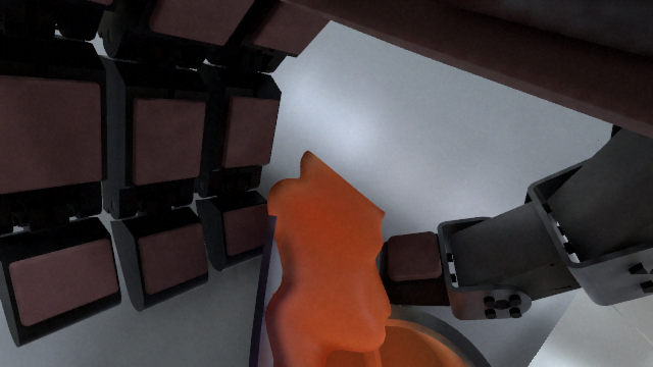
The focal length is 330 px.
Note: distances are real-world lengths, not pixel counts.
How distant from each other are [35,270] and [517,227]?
0.15 m

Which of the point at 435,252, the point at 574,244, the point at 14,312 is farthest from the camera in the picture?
the point at 435,252

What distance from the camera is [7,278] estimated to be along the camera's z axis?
0.286ft

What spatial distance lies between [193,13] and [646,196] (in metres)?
0.14

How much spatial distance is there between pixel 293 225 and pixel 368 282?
0.116ft

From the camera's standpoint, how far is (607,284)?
3.96 inches

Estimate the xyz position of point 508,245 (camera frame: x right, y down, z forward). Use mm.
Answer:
(67, 23, 120)

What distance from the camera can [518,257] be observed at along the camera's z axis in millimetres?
115

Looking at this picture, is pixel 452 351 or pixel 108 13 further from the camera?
pixel 452 351

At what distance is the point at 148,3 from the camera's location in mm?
84

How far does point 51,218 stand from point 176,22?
2.76 inches

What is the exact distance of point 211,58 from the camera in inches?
4.96

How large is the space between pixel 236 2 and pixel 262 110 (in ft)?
0.16

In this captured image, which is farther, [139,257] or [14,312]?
[139,257]

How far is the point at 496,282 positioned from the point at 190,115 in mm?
123

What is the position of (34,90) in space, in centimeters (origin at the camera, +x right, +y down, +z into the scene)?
(-7.1, -2.3, 7.9)

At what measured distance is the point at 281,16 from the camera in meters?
0.11

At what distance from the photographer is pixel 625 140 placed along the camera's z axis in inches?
4.07

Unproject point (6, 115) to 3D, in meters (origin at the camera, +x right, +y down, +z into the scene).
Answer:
(-0.075, -0.016, 0.077)

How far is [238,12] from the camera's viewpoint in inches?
3.81

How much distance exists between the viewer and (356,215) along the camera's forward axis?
12.5 cm

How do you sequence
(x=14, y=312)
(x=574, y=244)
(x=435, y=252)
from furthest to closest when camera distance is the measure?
1. (x=435, y=252)
2. (x=574, y=244)
3. (x=14, y=312)
